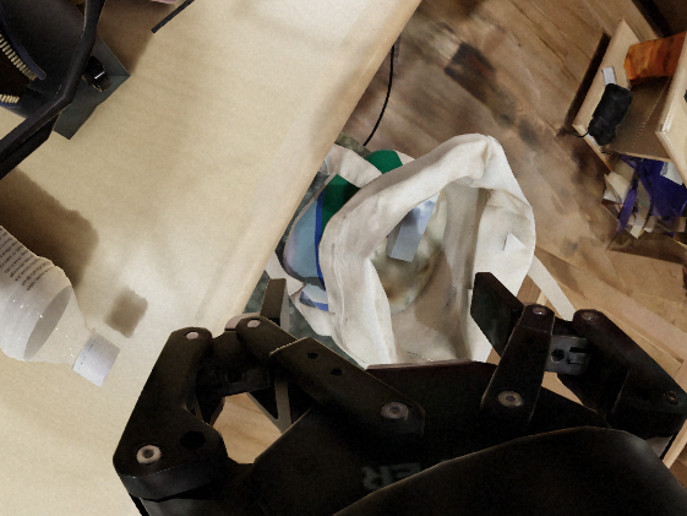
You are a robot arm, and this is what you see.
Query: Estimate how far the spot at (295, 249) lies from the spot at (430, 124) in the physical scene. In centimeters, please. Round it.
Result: 69
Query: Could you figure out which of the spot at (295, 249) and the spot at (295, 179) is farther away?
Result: spot at (295, 249)
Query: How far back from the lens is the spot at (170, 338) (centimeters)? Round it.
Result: 10
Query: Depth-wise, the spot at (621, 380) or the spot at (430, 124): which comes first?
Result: spot at (621, 380)
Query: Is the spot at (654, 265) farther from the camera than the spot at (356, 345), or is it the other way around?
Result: spot at (654, 265)
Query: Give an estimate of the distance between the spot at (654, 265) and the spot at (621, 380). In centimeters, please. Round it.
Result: 145
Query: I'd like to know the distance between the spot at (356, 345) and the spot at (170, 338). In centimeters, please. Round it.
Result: 28
